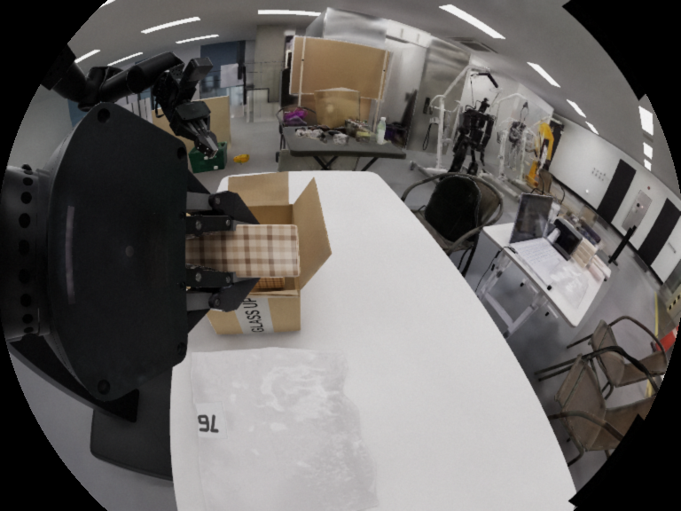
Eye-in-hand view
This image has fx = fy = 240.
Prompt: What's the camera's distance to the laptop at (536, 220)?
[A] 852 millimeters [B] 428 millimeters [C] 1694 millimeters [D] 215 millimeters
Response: A

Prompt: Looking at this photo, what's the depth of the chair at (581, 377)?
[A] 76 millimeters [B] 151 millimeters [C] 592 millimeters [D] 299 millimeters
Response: C

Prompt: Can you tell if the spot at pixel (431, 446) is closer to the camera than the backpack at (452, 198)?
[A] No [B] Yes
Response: B

